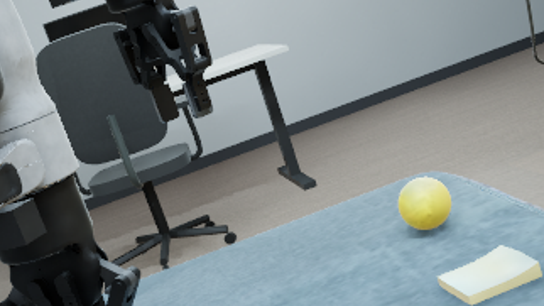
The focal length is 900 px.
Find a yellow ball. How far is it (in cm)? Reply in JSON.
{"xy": [428, 212], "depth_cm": 104.1}
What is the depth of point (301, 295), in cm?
100.7
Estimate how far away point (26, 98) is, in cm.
63.8
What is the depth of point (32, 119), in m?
0.638
